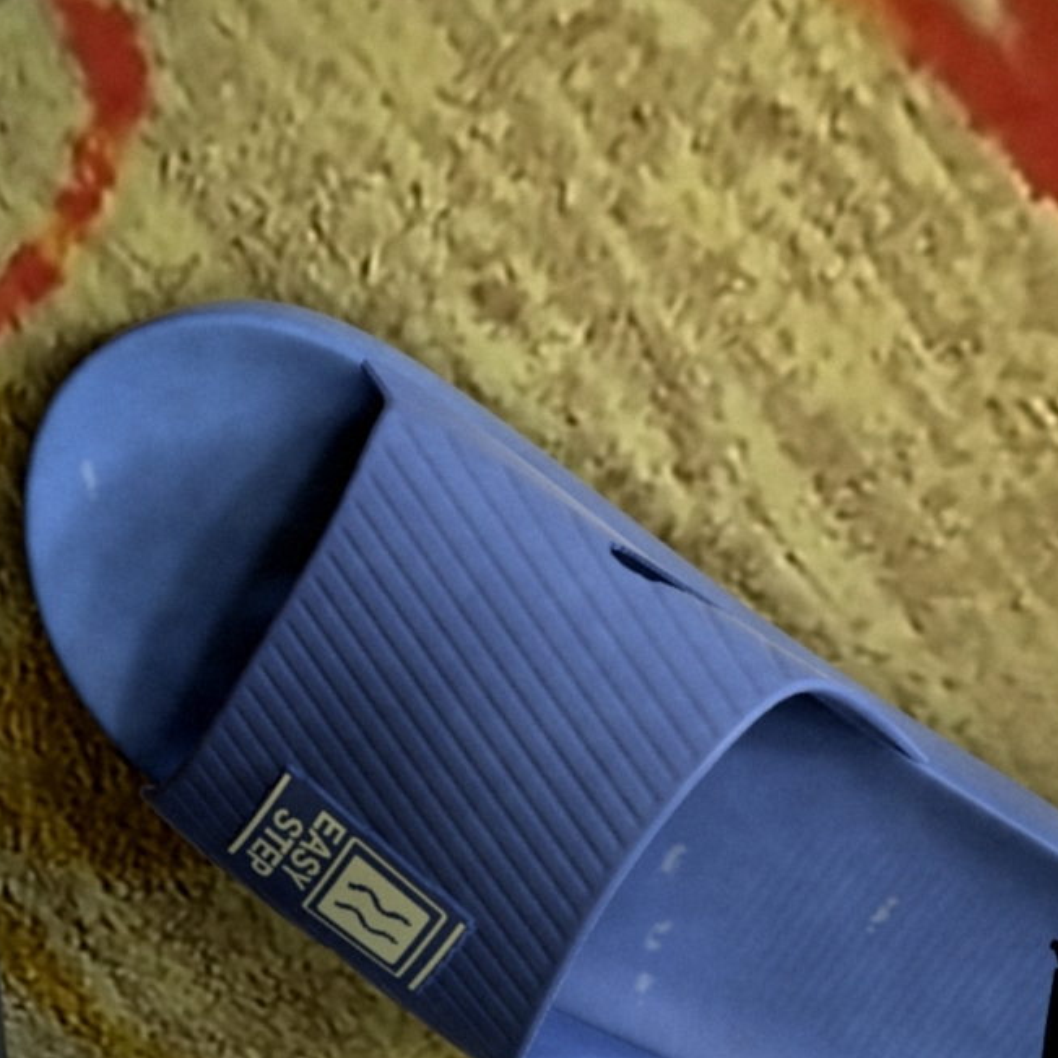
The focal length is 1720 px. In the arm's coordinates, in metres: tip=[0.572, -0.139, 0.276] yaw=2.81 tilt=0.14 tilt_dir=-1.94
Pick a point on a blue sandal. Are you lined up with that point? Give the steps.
Blue sandal: pixel (405, 748)
Spot straight below the gripper: (555, 423)
Offset right in the picture: about -0.025 m
Offset up in the picture: about -0.047 m
Picture right, in the arm's axes = (cos(yaw), sin(yaw)) = (cos(2.81), sin(2.81)) = (-0.946, 0.326)
Picture up, in the arm's axes = (-sin(yaw), cos(yaw)) = (-0.326, -0.946)
Move = offset right * picture right + offset up * picture up = -0.025 * (-0.946, 0.326) + (-0.047) * (-0.326, -0.946) = (0.039, 0.036) m
Target = tip + move = (0.572, -0.139) + (0.039, 0.036) = (0.611, -0.103) m
Length of the move = sqrt(0.039^2 + 0.036^2) = 0.053 m
Lined up (within 0.02 m)? 0.053 >= 0.02, so no
